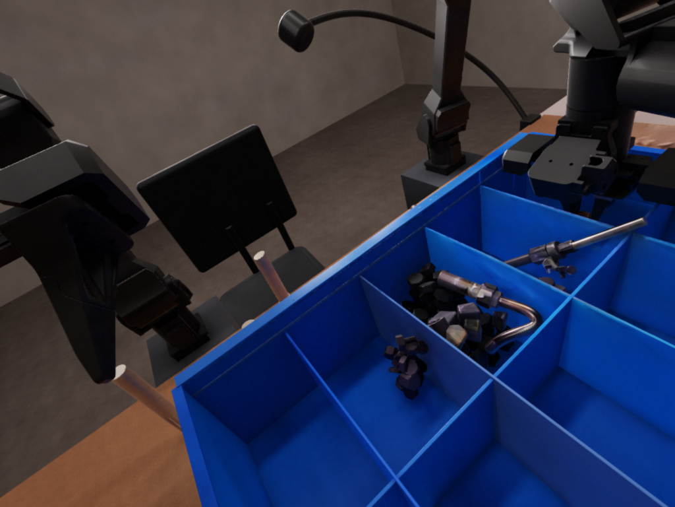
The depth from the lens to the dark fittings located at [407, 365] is 33.4 centimeters.
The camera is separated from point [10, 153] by 39.1 centimeters.
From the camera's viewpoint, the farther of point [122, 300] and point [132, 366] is point [132, 366].
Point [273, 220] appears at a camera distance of 113.4 centimeters.
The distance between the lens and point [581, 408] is 32.5 centimeters.
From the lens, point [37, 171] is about 14.1 centimeters away.
